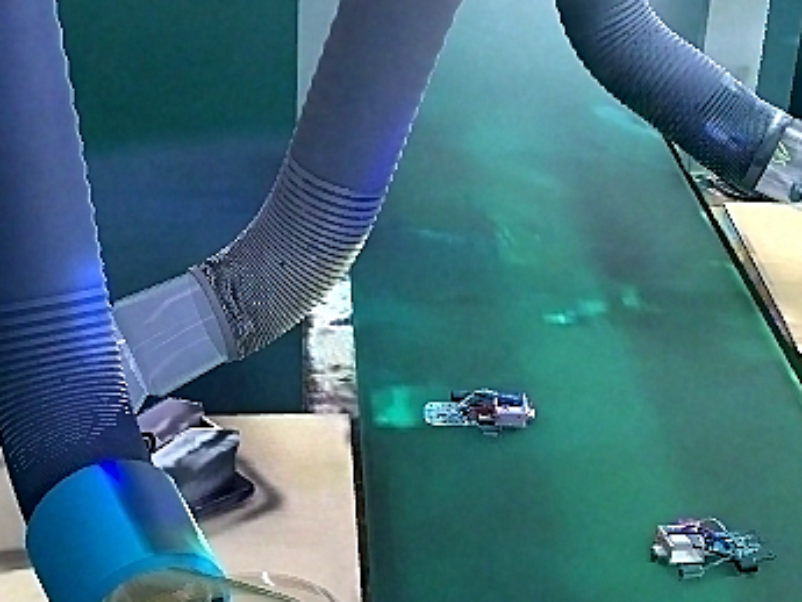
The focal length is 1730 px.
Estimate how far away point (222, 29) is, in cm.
231.5
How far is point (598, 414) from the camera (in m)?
1.432
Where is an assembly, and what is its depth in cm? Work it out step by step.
Location: (447, 414)
Edge pixels: (425, 413), (534, 413)
Size in the image = 534 - 425 = 109 px
Physical size ≈ 8.8 cm
Depth = focal length × physical size / size in the image = 1730 × 8.8 / 109 = 139.7 cm
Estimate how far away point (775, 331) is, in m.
1.571
